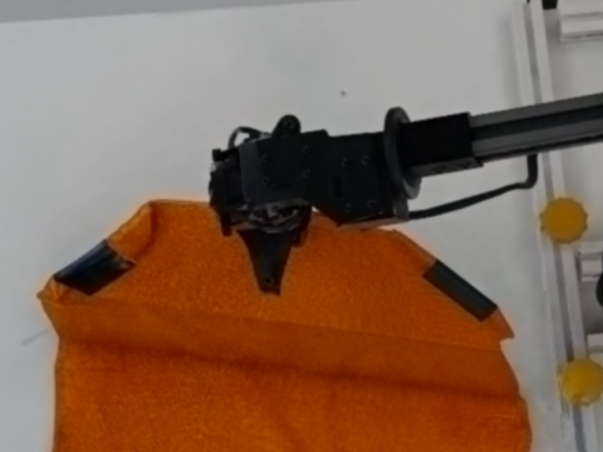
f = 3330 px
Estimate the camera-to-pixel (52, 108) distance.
Close to 7.0 feet.
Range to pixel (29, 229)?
It's 6.9 feet away.
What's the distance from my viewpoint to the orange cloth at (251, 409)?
The orange cloth at (251, 409) sits about 6.7 feet away.
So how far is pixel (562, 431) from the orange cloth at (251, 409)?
0.6 feet or so.
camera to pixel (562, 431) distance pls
Pixel (562, 431) sits about 6.7 feet away.
